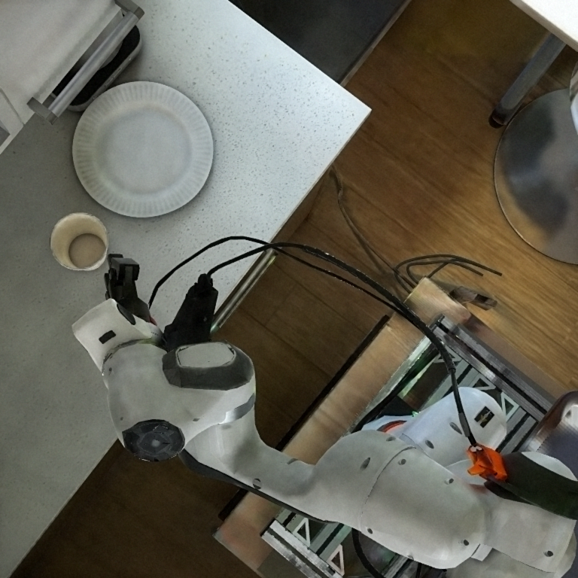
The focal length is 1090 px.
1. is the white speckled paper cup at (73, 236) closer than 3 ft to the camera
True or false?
False.
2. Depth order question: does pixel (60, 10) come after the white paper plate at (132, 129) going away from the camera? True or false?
False.
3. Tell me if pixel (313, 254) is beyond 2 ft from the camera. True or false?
True.
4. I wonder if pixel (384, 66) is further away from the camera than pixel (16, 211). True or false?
True.
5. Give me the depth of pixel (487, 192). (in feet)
9.1 ft.
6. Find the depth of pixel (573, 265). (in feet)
9.0 ft.
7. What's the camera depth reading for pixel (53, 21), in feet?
3.8 ft.
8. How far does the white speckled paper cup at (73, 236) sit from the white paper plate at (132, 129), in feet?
0.7 ft.
